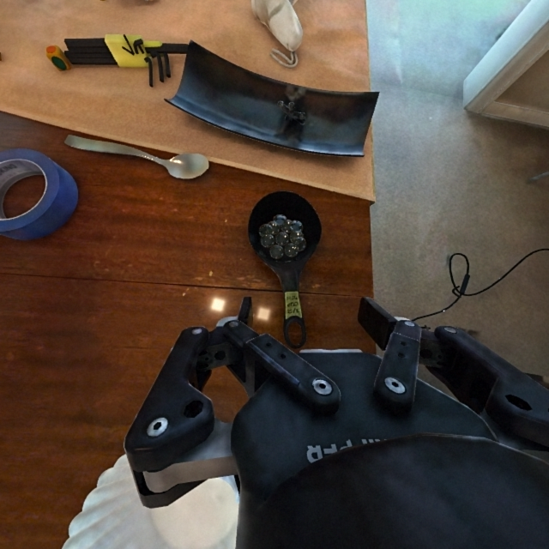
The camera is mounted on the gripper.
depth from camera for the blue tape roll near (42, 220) 23.1 cm
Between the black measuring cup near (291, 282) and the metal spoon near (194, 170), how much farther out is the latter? 6.1 cm
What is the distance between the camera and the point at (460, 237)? 111.1 cm
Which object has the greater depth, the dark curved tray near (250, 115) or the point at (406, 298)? The point at (406, 298)
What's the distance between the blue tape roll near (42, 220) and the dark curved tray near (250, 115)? 29.0 cm
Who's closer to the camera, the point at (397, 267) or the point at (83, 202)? The point at (83, 202)
